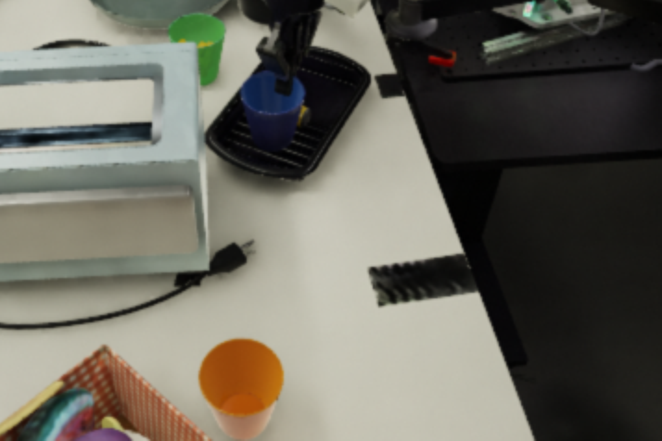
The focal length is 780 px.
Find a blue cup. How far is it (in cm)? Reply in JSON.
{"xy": [271, 123], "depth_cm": 93.5}
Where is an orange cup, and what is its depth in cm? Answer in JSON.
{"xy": [245, 399], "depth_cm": 77.2}
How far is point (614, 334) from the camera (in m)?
1.647
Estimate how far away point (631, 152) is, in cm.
106.2
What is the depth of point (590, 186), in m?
1.939
